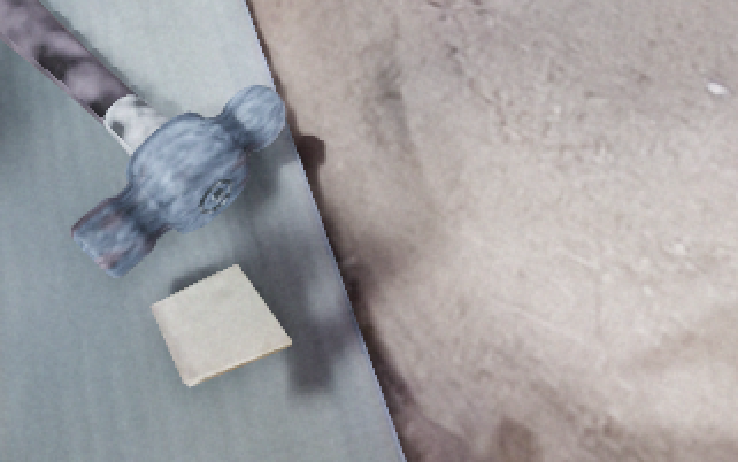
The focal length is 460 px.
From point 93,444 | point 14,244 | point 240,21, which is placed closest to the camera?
point 93,444

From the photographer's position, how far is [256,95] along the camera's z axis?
17.4 centimetres

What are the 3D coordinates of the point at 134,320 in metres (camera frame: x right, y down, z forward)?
(-0.087, 0.033, 0.156)

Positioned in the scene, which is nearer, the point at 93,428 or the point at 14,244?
the point at 93,428

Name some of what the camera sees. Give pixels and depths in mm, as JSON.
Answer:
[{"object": "ball peen hammer", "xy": [185, 194], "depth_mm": 152}, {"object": "small cream square slab", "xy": [235, 329], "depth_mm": 150}]

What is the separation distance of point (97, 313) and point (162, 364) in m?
0.03

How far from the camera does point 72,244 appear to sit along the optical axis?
165mm

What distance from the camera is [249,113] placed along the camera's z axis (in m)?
0.17

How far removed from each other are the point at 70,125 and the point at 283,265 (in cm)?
11.8

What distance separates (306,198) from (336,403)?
0.273ft

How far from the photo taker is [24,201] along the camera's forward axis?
0.17 meters

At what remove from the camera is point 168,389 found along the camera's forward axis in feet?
0.48

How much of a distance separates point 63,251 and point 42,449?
7.4 centimetres

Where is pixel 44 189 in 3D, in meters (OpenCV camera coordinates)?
(-0.135, -0.018, 0.174)

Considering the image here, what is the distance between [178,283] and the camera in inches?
6.49

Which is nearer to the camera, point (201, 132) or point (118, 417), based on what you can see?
point (118, 417)

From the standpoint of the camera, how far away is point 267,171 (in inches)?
7.62

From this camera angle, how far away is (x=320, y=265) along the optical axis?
0.18 meters
